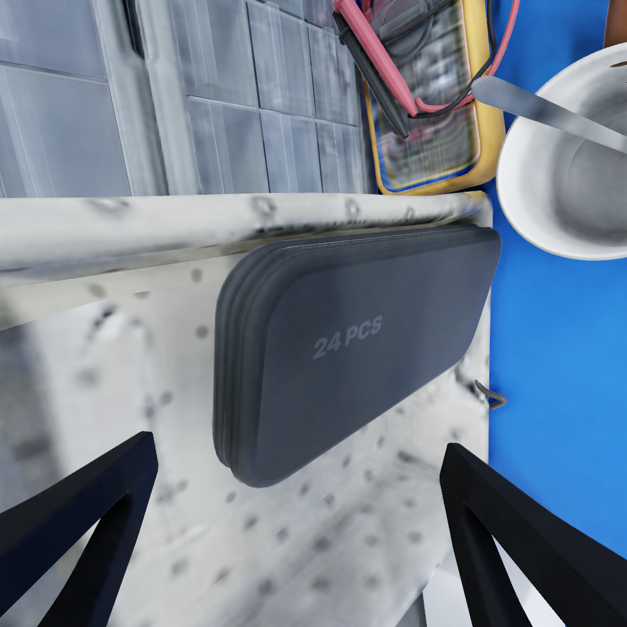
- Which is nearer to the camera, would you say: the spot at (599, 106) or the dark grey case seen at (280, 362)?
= dark grey case seen at (280, 362)
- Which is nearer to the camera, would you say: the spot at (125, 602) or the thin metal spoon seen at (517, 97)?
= thin metal spoon seen at (517, 97)
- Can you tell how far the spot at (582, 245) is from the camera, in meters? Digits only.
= 0.185
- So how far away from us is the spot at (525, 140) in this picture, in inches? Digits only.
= 7.1
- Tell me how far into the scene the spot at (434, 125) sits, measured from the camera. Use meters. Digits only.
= 0.243
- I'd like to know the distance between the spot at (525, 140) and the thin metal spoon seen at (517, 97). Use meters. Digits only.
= 0.032
